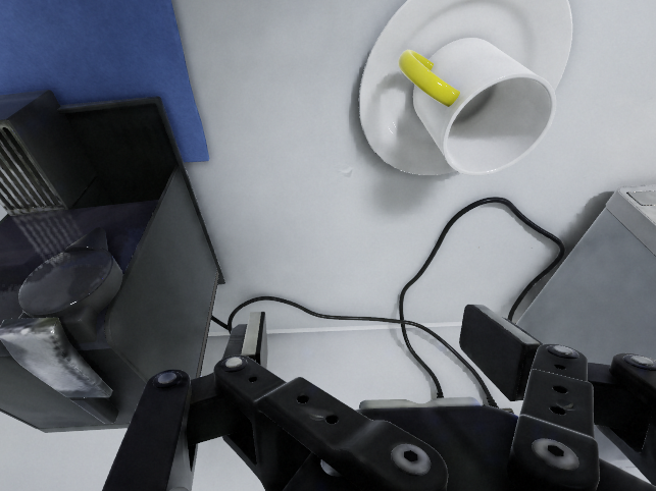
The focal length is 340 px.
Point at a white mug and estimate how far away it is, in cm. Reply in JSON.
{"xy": [465, 94], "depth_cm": 25.7}
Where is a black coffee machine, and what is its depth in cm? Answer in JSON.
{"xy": [18, 331], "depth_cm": 22.1}
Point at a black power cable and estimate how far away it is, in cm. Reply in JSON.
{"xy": [547, 233], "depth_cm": 47.7}
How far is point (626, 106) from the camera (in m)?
0.363
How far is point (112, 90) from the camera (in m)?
0.342
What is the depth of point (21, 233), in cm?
32.9
